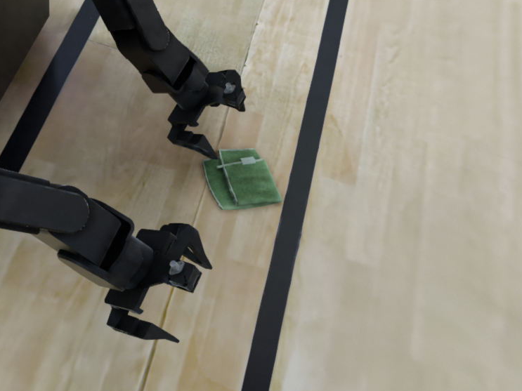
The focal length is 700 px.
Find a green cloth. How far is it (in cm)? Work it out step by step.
Position in the image: (239, 170)
Edges: (207, 185), (269, 171)
Size in the image = √((269 − 207)² + (185 − 171)²) = 64 px
Real size ≈ 11.2 cm
Distance from the camera = focal length × real size / size in the image = 700 × 11.2 / 64 = 122.5 cm
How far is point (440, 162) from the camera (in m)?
1.260
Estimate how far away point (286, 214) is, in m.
1.142
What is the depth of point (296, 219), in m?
1.140
